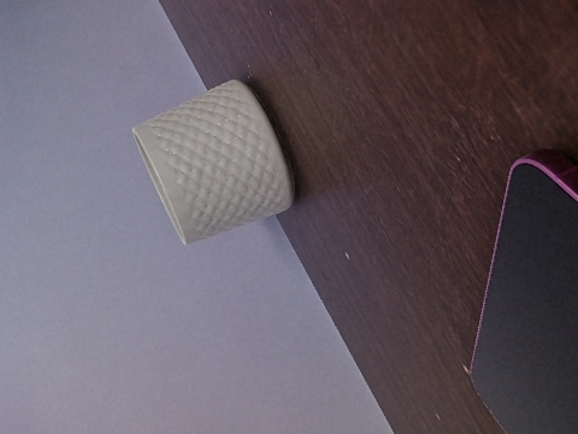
| distant one of the cream mug at (211, 146), pixel (440, 176) | the cream mug at (211, 146) |
| farther item, pixel (546, 268) vs pixel (401, 156) | pixel (401, 156) |
| camera range to pixel (493, 164) | 196 mm |
| viewer distance to pixel (128, 426) | 515 mm |
| pixel (390, 119) camera distance | 251 mm |
| 3D distance between pixel (384, 154) and the cream mug at (211, 146) | 161 mm |
| Euclidean distance pixel (128, 426) to pixel (440, 176) | 389 mm |
| Euclidean pixel (401, 156)–pixel (546, 268) | 96 mm |
